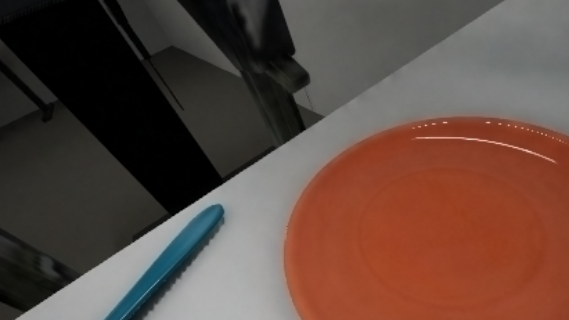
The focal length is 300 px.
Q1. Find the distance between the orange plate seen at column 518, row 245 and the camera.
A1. 2.7 inches

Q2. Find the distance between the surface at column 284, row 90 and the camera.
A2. 7.7 inches

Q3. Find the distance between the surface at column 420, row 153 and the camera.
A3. 4.4 inches

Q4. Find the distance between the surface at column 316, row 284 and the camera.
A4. 3.2 inches

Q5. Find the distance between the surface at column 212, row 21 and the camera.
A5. 7.6 inches

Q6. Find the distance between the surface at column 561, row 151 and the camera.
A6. 3.2 inches

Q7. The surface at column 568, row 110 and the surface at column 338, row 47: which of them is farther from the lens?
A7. The surface at column 338, row 47

